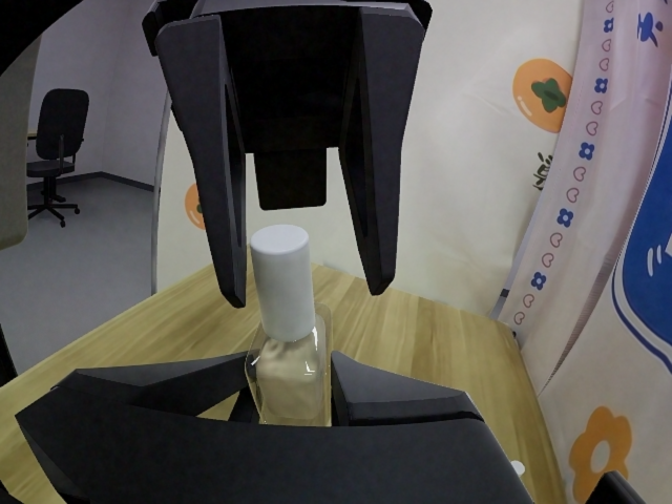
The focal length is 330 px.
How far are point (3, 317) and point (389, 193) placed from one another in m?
1.95

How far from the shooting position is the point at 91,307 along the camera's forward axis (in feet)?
4.56

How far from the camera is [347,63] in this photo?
0.10m

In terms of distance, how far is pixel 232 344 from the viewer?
0.40 metres

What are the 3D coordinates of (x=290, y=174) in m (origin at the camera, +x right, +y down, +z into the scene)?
(-0.026, -0.044, 0.186)

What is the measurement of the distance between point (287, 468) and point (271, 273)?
52 millimetres

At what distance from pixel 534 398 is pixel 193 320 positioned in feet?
1.68

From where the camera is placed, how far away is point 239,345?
40.1cm

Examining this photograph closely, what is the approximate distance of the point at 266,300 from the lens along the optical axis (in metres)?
0.08

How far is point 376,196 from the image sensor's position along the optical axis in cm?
7.6

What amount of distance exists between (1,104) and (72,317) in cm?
153.1

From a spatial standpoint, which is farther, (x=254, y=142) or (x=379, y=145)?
(x=254, y=142)

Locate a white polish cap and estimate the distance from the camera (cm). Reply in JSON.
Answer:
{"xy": [286, 244], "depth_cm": 7.9}

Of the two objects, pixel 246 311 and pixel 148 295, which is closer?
pixel 246 311

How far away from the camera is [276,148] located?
0.14m

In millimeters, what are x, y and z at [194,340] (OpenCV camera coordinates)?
(-179, 112, 384)

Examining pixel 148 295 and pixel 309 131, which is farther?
pixel 148 295

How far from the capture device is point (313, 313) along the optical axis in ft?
0.30
